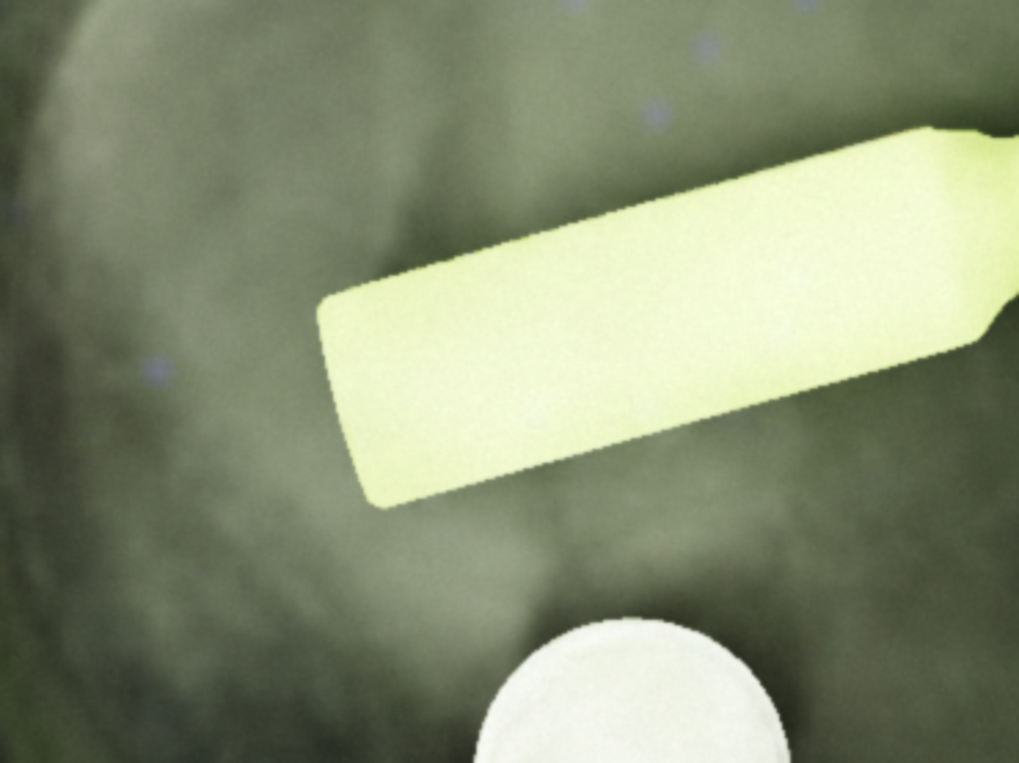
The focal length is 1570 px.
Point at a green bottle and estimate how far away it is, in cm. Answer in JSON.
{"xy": [607, 334], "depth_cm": 19.6}
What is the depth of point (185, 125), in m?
0.237
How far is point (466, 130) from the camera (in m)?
0.236
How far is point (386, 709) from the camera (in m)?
0.242
